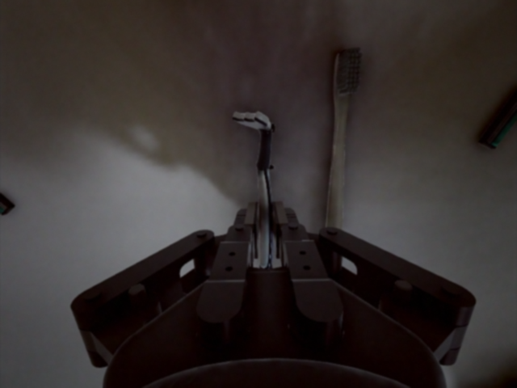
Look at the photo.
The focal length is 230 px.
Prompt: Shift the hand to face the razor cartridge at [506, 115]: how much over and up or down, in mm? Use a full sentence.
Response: To center the razor cartridge at [506, 115] on the tool axis, the gripper moves 152 mm right and 65 mm up.

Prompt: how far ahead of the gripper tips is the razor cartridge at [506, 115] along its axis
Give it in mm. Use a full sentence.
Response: Only counting the approach direction, the razor cartridge at [506, 115] is forward of the fingertip plane by 15 mm.

